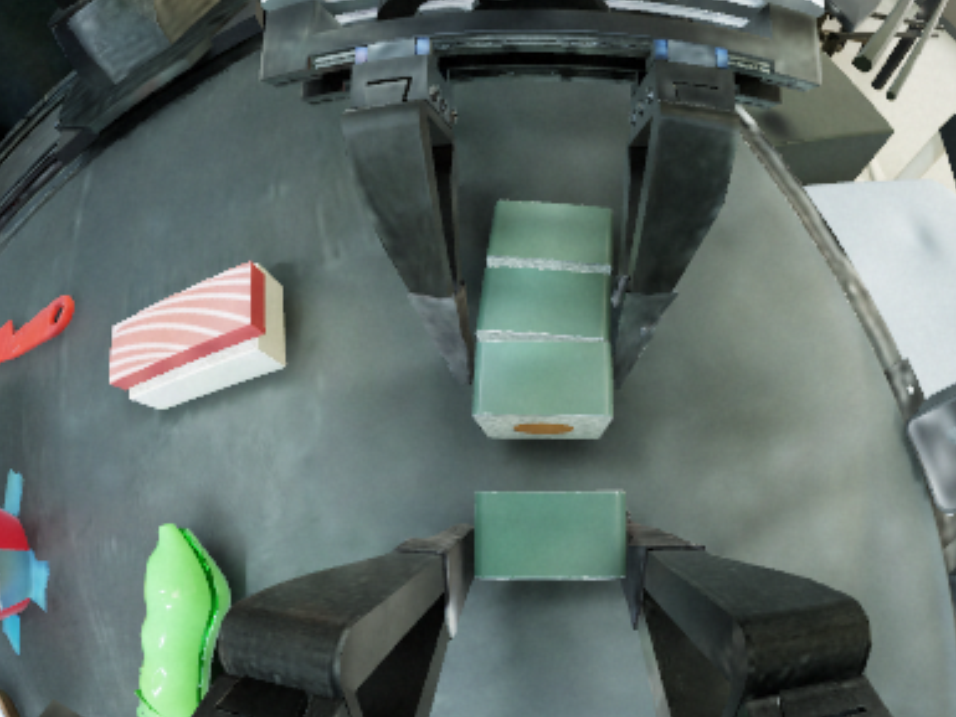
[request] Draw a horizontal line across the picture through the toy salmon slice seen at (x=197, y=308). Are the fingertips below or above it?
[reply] The fingertips appear below the toy salmon slice seen at (x=197, y=308) in the picture.
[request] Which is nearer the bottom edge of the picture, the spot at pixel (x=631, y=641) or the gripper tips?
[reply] The spot at pixel (x=631, y=641) is closer to the bottom edge than the gripper tips.
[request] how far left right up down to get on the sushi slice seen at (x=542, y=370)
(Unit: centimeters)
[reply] Move the gripper 0.2 cm left and 4.5 cm up.
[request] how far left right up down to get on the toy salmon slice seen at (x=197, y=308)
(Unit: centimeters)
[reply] Move the gripper 12.5 cm left and 6.6 cm up.
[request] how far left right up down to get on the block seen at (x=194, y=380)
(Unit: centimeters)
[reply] Move the gripper 13.5 cm left and 3.8 cm up.
